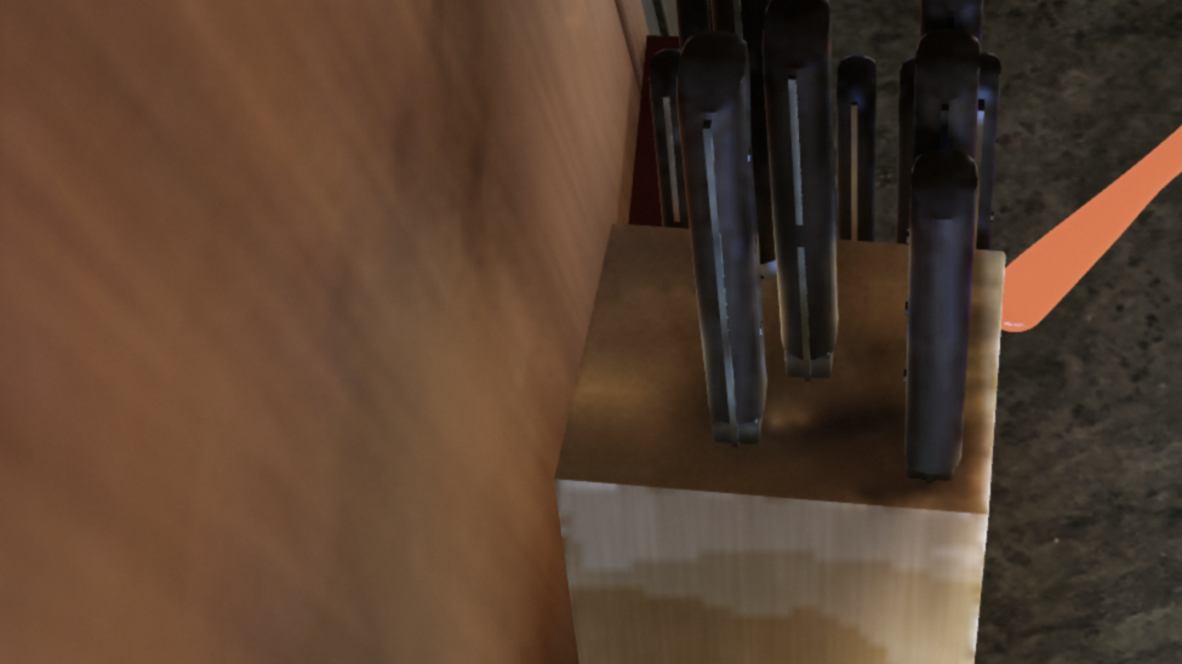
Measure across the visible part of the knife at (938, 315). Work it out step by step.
True span ≈ 1.4 cm
Edge pixels: (905, 314), (969, 317)
Apparent span = sqrt((969 - 905)^2 + (317 - 314)^2) = 64 px
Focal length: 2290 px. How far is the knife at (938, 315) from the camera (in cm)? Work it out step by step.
Distance = focal length * true span / apparent span = 2290 * 1.4 / 64 = 50.1 cm
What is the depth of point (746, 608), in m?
0.60
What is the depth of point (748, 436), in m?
0.57
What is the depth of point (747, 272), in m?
0.52
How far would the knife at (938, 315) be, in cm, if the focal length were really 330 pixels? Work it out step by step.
Distance = focal length * true span / apparent span = 330 * 1.4 / 64 = 7.2 cm
